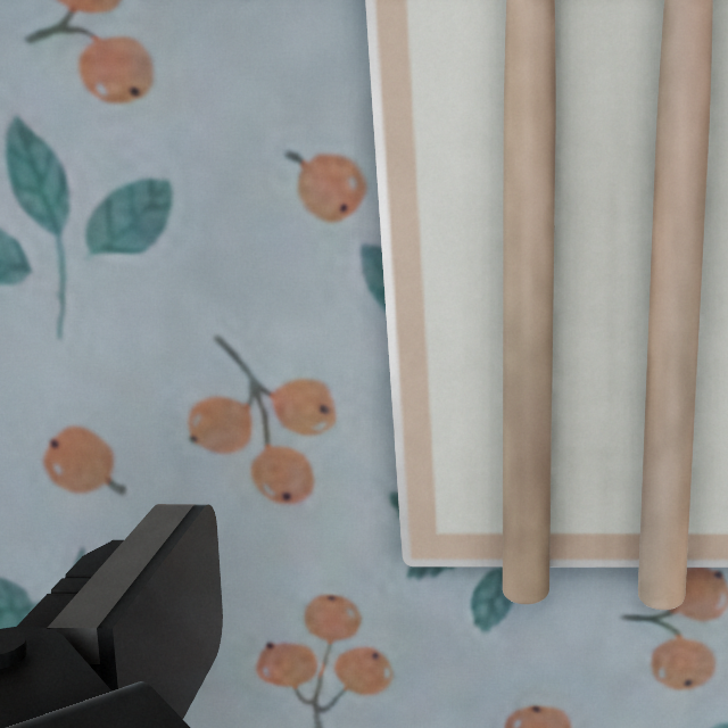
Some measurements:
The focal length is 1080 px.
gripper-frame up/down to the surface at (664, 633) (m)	down by 0.133
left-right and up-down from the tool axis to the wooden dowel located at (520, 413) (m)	left by 0.002, then down by 0.040
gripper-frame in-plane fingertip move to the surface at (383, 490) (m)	left by 0.051, then down by 0.077
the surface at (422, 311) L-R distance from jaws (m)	left by 0.035
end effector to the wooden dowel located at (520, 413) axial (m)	0.200
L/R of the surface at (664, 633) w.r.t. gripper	right
